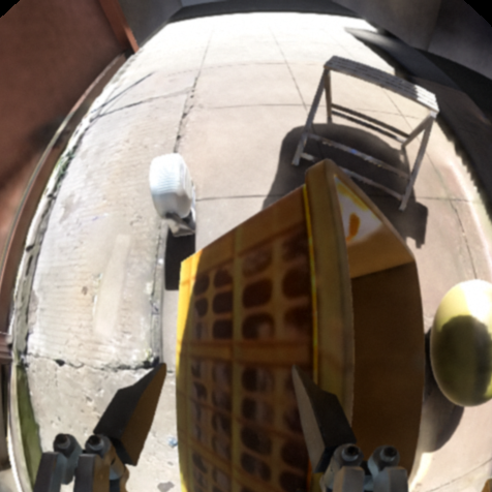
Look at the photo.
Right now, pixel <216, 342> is 13.6cm from the gripper tips.
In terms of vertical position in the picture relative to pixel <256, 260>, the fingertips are further down.
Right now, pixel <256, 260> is 11.9cm from the gripper tips.
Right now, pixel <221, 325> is 13.0cm from the gripper tips.
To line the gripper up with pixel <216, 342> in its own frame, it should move 2.1cm left and 6.0cm down.
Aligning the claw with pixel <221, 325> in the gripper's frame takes 1.5cm left and 3.9cm down.
